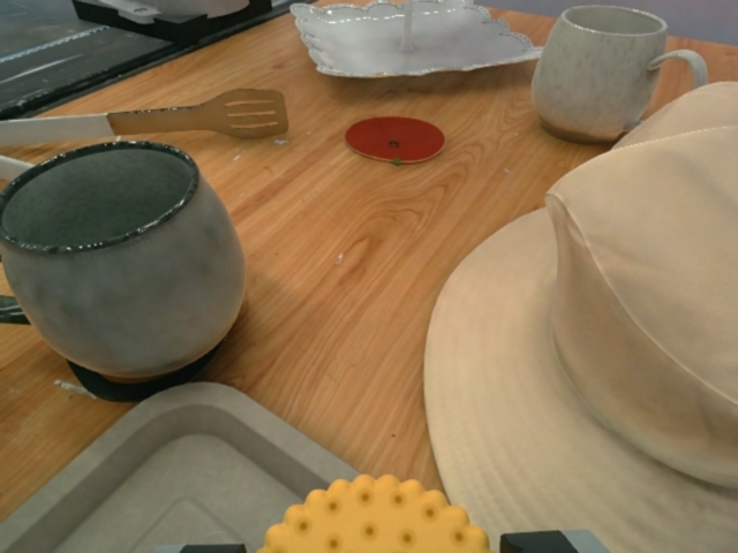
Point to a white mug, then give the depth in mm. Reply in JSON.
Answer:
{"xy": [625, 60], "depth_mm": 344}

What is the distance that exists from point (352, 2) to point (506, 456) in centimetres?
72.3

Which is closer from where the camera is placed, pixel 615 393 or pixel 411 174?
pixel 615 393

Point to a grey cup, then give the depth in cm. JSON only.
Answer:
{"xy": [127, 278], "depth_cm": 17.6}

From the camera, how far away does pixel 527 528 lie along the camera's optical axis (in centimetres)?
17.0

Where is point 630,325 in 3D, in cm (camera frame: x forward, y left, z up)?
(13.8, -7.8, -1.5)

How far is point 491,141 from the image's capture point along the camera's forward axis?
407 millimetres

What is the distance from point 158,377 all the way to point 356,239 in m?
0.146

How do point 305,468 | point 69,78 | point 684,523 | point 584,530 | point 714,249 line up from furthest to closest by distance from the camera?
point 69,78
point 305,468
point 684,523
point 714,249
point 584,530

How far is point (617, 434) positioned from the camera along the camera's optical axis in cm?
17.3

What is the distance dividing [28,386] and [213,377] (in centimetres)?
9.0

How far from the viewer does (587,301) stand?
15.9 centimetres

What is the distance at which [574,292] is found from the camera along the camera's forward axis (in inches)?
6.58

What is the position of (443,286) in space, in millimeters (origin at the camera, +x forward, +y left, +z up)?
(280, -45, -6)

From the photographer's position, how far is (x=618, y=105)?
0.363 metres

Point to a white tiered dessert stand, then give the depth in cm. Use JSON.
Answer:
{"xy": [465, 25], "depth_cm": 58.8}

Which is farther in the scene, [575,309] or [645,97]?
[645,97]

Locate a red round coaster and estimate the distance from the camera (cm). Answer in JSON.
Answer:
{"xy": [403, 142], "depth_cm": 39.8}

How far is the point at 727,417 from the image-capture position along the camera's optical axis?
125 mm

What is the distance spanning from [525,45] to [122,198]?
0.451 meters

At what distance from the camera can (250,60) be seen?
0.540m
